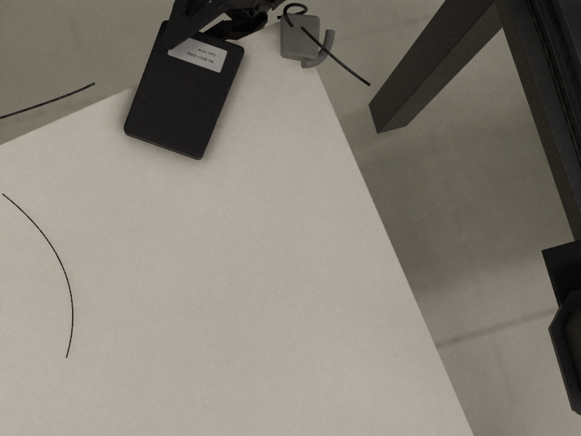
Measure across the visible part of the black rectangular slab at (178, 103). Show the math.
True size ≈ 9.9 cm
Edges: (162, 148), (204, 33)
Size in pixels = √((204 − 162)² + (148 − 33)²) = 122 px
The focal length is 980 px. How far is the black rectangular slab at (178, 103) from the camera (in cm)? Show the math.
Distance = focal length × true size / size in pixels = 980 × 9.9 / 122 = 79.5 cm
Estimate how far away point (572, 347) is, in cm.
74.0
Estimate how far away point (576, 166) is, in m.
0.797
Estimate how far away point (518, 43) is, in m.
0.813
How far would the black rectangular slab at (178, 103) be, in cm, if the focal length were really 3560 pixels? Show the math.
Distance = focal length × true size / size in pixels = 3560 × 9.9 / 122 = 288.9 cm
